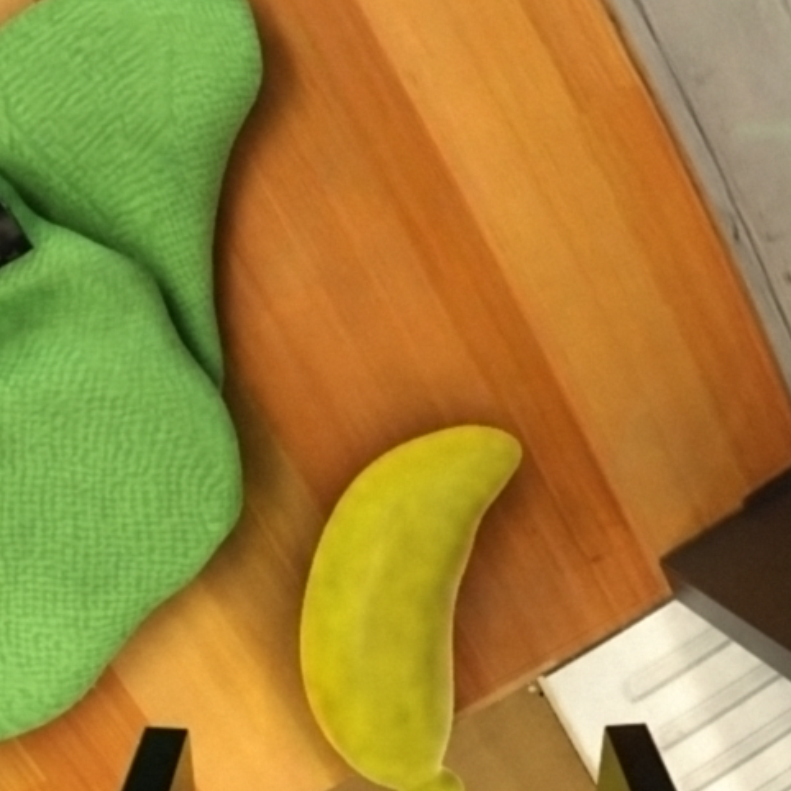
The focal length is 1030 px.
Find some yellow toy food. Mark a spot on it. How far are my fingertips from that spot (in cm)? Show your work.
Where the fingertips would meet: at (396, 750), depth ≈ 16.2 cm
Yellow toy food: at (389, 698), depth ≈ 19.5 cm
Forward = object depth - fingertip depth = 19.5 - 16.2 = 3.3 cm
Right of the fingertips ≈ -0.1 cm
Down from the fingertips ≈ 0.3 cm
Straight-line distance = √(forward² + right² + down²) = √(3.3² + (-0.1)² + 0.3²) = 3.3 cm
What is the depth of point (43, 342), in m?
0.196
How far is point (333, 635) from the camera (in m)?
0.195
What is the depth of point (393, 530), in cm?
19.4
